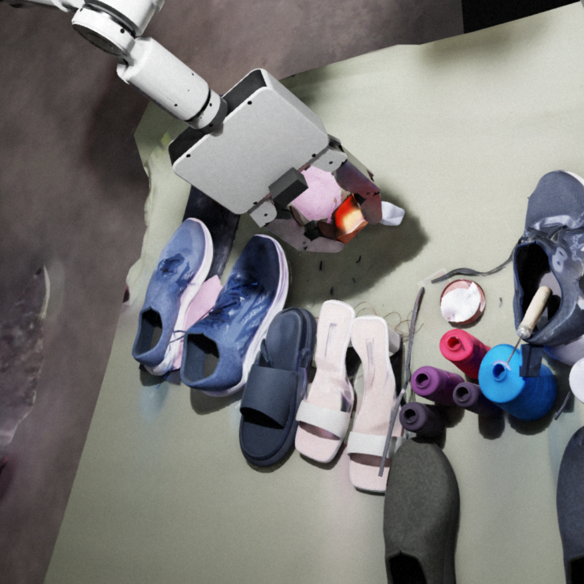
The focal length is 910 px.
the dark grey shoe at (429, 524) vs the heeled sandal at (333, 383), which is further away
Answer: the heeled sandal
I'd like to know which is nearer the camera: the blue sneakers at (265, 290) or the awl at (529, 317).
Answer: the awl
Less than 2 feet from the camera: is that where the spot at (519, 406) is? Reply YES or NO.
Answer: NO
